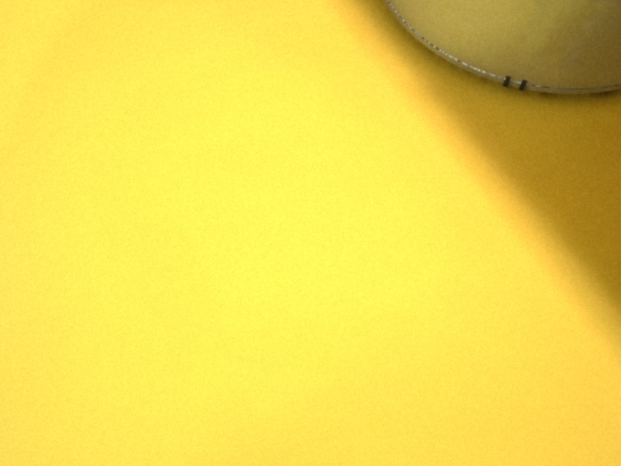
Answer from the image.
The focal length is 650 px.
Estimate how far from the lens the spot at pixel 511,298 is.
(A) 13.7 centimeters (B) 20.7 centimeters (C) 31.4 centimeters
(A) 13.7 centimeters
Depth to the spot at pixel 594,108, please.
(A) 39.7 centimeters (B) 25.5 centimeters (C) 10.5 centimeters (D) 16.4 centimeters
(D) 16.4 centimeters
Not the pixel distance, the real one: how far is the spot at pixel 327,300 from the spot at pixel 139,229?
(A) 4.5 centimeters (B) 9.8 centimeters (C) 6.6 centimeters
(A) 4.5 centimeters
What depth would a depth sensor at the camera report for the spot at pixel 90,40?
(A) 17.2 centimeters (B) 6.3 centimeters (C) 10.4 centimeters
(A) 17.2 centimeters
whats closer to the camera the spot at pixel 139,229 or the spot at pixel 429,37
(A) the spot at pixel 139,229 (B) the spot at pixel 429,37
(A) the spot at pixel 139,229
